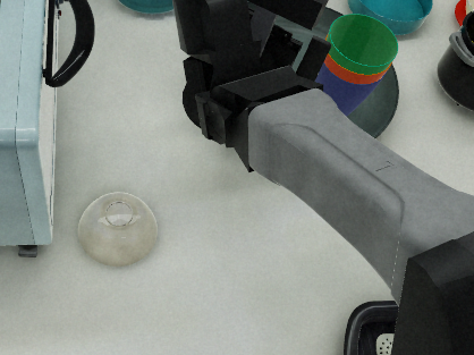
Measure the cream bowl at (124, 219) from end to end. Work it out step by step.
Real size ≈ 7.7 cm
Endpoints: (90, 257), (145, 203)
Apparent size = √((145 - 90)² + (257 - 203)²) = 77 px
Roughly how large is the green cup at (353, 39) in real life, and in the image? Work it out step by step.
Real size ≈ 7.7 cm
Endpoints: (330, 28), (393, 60)
Apparent size = √((393 - 330)² + (60 - 28)²) = 71 px
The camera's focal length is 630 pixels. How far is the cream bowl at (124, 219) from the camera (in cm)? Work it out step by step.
Distance from the camera = focal length · real size / apparent size = 630 · 7.7 / 77 = 63.0 cm
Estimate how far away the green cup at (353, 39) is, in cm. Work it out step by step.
Distance from the camera = focal length · real size / apparent size = 630 · 7.7 / 71 = 68.3 cm
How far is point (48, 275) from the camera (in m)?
0.621
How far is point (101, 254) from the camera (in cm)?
62.5
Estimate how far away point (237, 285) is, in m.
0.638
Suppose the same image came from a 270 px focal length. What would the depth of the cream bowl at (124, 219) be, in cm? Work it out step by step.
Distance from the camera = focal length · real size / apparent size = 270 · 7.7 / 77 = 27.0 cm
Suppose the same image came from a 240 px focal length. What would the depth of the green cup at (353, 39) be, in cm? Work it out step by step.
Distance from the camera = focal length · real size / apparent size = 240 · 7.7 / 71 = 26.0 cm
